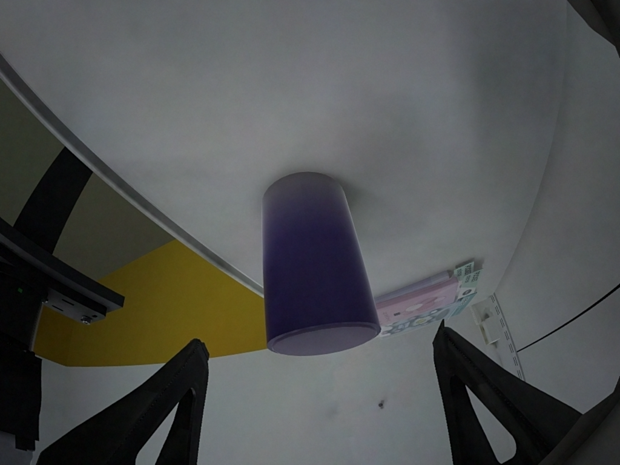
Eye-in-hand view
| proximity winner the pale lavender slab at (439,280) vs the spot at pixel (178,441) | spot at pixel (178,441) |
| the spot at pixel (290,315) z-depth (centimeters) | 10 |
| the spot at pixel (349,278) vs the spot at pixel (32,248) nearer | spot at pixel (349,278) |
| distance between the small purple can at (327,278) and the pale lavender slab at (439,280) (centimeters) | 22 |
